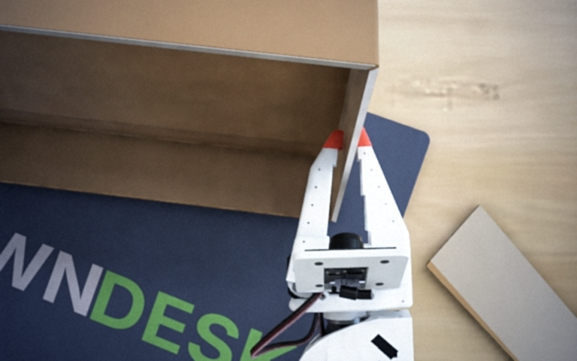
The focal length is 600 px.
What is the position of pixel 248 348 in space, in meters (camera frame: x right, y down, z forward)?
(-0.030, 0.125, 0.449)

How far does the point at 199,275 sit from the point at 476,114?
0.240 metres

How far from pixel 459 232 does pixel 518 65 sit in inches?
5.23

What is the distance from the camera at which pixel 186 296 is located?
454 mm

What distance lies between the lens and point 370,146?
0.333 m

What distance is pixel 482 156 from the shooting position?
1.475 ft

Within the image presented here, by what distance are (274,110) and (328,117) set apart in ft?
0.114

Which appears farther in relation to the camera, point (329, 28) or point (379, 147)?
point (379, 147)

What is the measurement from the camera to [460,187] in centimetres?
44.9

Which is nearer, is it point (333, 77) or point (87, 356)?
point (333, 77)

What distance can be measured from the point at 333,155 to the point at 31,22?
164 mm

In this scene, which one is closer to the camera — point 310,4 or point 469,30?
point 310,4

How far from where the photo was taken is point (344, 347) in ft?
1.040

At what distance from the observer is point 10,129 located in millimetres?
452

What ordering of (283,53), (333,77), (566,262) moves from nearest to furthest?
(283,53), (333,77), (566,262)

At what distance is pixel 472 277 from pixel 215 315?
0.191 meters

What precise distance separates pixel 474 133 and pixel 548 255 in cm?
10.4

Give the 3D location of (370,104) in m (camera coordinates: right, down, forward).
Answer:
(0.062, -0.057, 0.456)

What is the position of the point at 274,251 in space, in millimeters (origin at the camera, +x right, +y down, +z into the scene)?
(-10, 53, 452)

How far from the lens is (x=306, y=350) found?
12.81 inches

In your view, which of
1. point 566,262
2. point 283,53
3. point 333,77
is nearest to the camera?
point 283,53

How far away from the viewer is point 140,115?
416mm

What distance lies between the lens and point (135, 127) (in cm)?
43.5
